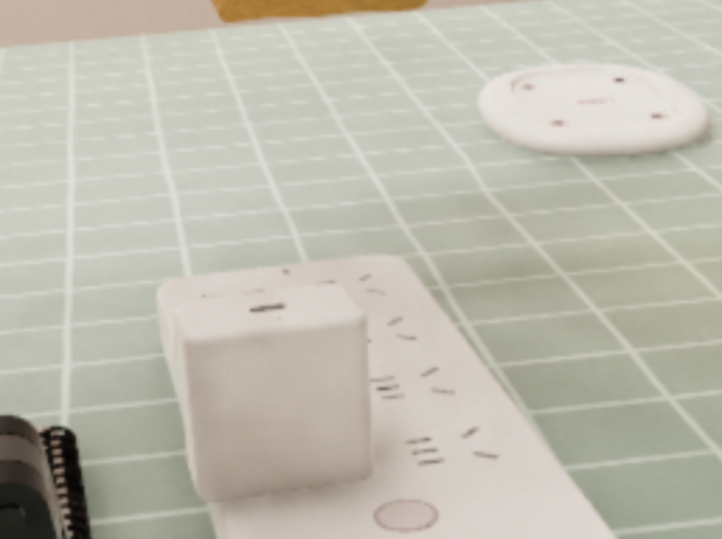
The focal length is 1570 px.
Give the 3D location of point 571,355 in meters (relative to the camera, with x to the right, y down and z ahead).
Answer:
(0.072, 0.029, 0.539)

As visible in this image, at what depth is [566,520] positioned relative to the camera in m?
0.38

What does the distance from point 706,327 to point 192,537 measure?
0.708ft

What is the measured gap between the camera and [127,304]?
60.4cm

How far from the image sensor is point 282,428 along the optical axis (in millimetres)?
388

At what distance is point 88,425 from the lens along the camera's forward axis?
1.651 ft

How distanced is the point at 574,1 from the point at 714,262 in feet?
1.77

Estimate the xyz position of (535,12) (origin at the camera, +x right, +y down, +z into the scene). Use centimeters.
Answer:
(11.9, -17.6, 109.2)

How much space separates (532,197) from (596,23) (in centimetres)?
37.4

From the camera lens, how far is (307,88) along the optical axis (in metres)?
0.92

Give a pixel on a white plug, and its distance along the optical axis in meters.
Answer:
(265, 408), 0.385 meters

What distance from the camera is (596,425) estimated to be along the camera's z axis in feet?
1.60

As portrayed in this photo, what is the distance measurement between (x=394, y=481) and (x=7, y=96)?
0.60 m

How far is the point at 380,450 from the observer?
0.42 metres

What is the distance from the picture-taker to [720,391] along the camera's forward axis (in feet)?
1.66
